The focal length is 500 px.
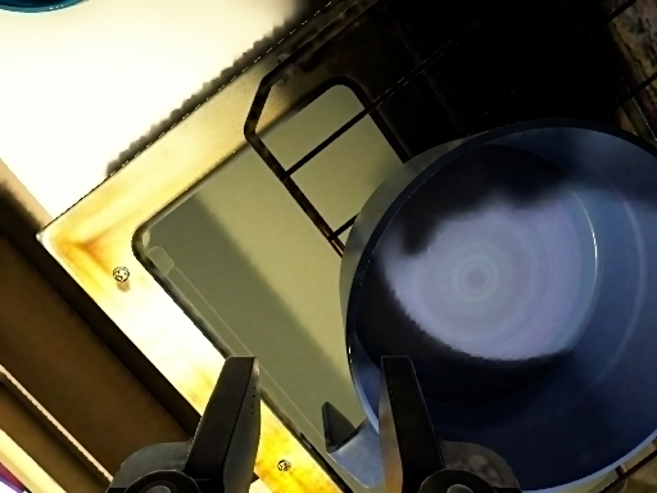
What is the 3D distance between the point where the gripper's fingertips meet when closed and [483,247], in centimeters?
8.9

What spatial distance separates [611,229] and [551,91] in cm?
11.1

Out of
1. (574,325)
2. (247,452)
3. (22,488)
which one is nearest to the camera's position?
(247,452)

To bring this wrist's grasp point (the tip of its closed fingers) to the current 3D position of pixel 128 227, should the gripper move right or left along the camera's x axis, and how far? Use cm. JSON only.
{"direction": "left", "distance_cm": 9.3}

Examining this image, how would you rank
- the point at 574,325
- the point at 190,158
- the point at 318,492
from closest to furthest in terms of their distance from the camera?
the point at 574,325, the point at 190,158, the point at 318,492

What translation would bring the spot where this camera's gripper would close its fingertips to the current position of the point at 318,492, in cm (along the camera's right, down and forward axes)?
(-0.3, 10.4, 16.3)

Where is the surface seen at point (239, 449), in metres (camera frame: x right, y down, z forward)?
(-0.016, 0.038, 0.092)

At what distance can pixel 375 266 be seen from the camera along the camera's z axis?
0.570 ft

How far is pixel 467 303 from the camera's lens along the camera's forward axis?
181 mm

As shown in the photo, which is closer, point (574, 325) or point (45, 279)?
point (574, 325)

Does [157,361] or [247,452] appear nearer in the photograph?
[247,452]

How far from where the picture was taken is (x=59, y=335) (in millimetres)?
482

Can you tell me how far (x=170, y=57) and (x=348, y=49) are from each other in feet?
0.389

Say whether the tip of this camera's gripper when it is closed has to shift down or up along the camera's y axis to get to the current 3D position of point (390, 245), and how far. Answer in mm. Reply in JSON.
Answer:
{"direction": "up", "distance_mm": 34}

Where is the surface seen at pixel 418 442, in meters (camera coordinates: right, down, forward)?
(0.015, 0.033, 0.085)

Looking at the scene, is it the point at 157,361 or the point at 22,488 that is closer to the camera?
the point at 157,361

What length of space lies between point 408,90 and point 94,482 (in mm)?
396

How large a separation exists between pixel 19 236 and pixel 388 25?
0.454 meters

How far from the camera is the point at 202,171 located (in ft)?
0.783

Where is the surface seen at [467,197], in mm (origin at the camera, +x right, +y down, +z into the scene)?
(48, -17, 173)

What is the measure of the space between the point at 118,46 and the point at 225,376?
253 millimetres

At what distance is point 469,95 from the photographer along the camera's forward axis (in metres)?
0.244

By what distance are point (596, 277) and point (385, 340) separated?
8.1 cm

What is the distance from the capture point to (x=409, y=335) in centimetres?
18.1

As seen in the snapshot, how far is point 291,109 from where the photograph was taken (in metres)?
0.238

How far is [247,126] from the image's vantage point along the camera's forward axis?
0.153m

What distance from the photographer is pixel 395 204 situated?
0.124 m
